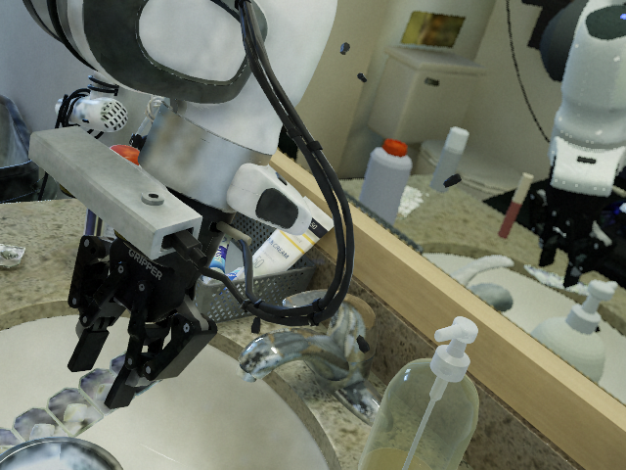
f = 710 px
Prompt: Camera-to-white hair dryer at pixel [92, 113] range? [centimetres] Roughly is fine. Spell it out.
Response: One hundred sixteen centimetres

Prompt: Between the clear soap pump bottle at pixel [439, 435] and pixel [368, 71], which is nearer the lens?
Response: The clear soap pump bottle at pixel [439, 435]

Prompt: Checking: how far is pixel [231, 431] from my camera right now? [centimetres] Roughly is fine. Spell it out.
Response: Seventy-seven centimetres

